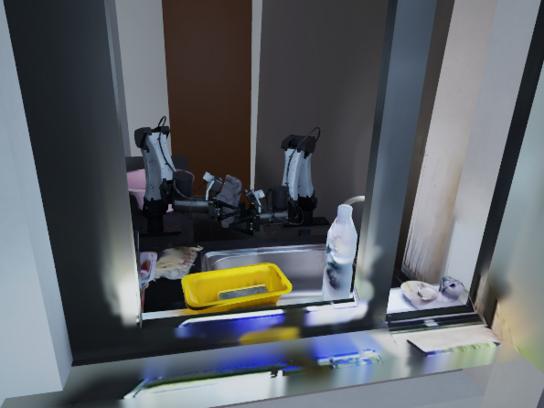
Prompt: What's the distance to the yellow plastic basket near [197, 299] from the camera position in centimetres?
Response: 80.7cm.

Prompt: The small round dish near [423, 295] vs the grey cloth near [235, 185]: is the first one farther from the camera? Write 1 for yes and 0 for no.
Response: 0

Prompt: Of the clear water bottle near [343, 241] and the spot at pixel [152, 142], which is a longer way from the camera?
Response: The spot at pixel [152, 142].

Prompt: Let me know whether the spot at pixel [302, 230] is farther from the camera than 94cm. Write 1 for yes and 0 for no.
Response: 1

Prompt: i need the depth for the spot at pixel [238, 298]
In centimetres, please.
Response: 73.5cm.

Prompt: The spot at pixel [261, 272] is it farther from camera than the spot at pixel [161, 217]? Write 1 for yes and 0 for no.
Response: 0

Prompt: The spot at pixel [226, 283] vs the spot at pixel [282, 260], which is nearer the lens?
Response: The spot at pixel [226, 283].

